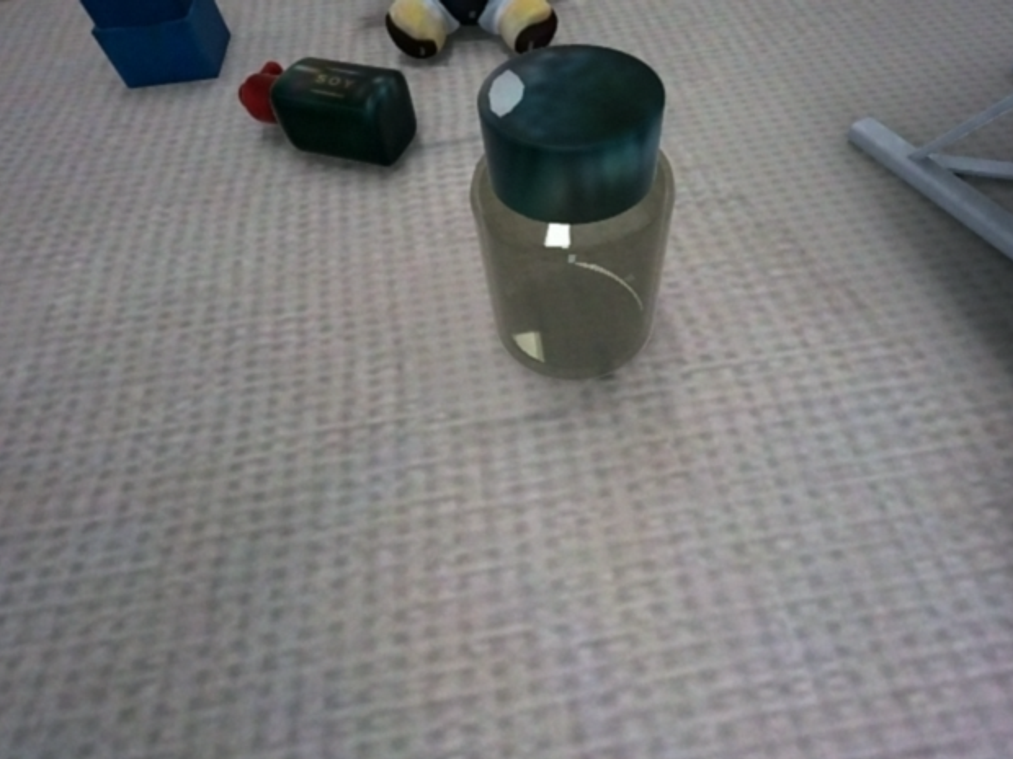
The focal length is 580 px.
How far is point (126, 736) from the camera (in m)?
0.189
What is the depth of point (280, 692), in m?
0.194
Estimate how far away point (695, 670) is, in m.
0.193
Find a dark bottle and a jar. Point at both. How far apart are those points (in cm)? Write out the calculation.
Dark bottle: at (363, 118), depth ~ 31.2 cm
Jar: at (579, 289), depth ~ 20.4 cm
Offset across the image ~ 15.8 cm
Depth offset = 31.2 - 20.4 = 10.8 cm
Distance = sqrt(offset across the image**2 + depth offset**2) = sqrt(15.8**2 + 10.8**2) = 19.1 cm
